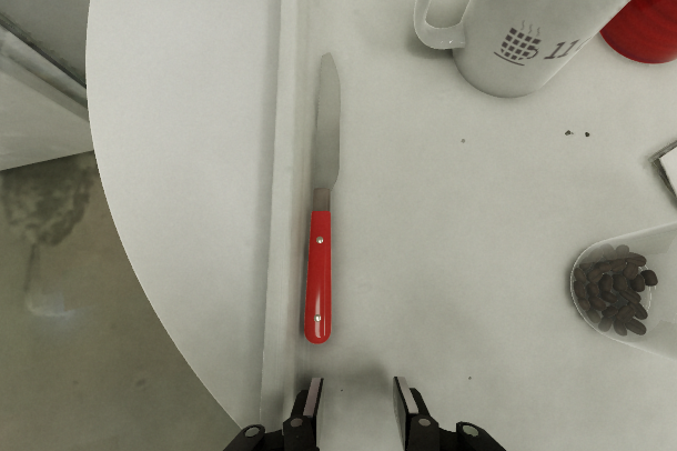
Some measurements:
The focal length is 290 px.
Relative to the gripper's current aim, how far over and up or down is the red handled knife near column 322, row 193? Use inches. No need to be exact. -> 1in to the left and 5in up, roughly.
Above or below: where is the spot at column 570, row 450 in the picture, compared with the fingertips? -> In the picture, the spot at column 570, row 450 is below the fingertips.
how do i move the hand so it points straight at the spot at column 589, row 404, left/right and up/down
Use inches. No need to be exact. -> Translate 6in to the right and 1in down.
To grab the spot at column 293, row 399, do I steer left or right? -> Left for the spot at column 293, row 399.
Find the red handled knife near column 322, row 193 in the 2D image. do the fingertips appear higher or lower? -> The fingertips are lower in the 2D image.
